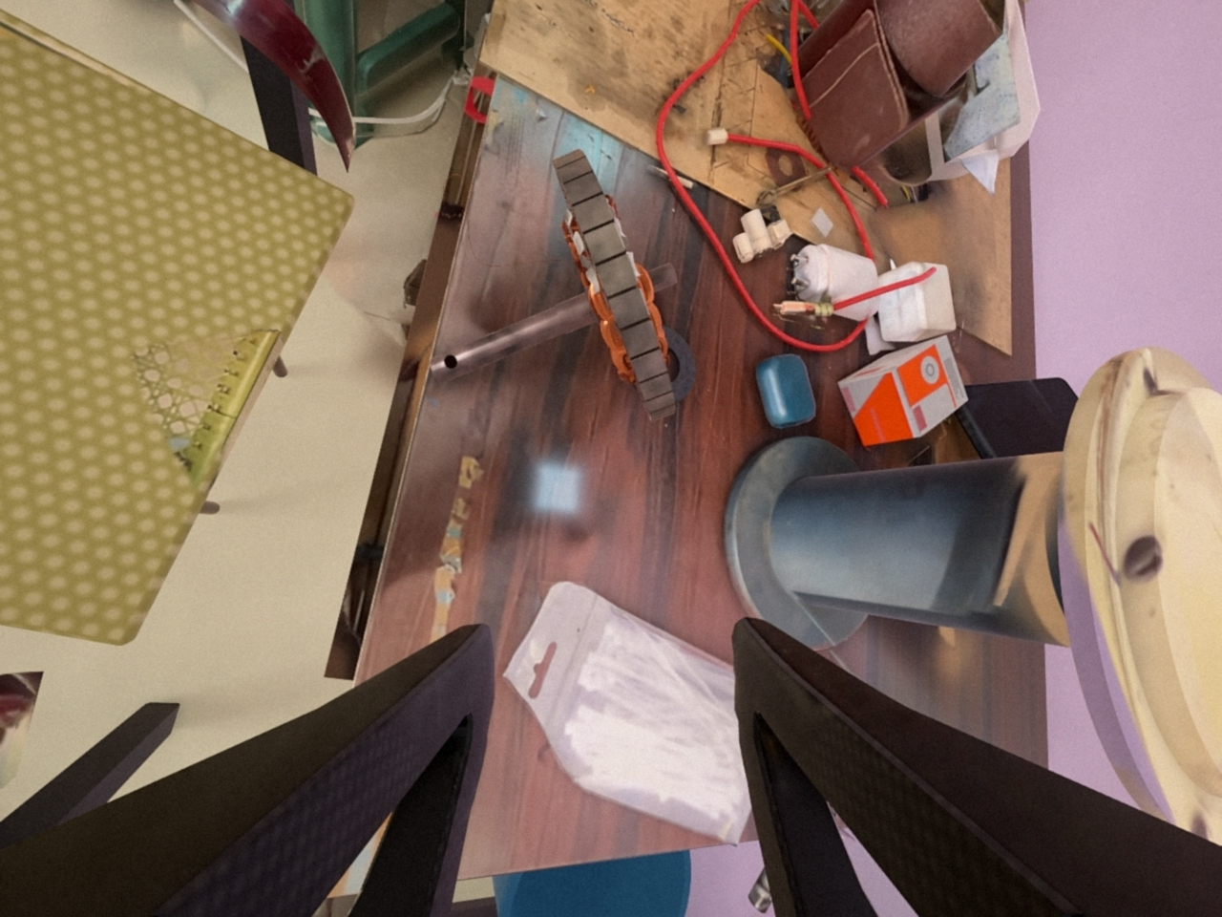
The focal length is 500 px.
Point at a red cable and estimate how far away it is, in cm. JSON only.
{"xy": [674, 98], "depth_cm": 34.7}
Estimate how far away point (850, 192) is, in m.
0.431
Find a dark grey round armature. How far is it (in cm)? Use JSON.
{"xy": [625, 285], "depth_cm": 18.4}
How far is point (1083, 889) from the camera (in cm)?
2.7
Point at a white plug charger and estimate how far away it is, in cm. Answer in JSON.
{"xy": [838, 275], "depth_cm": 37.4}
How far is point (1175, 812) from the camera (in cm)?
15.0
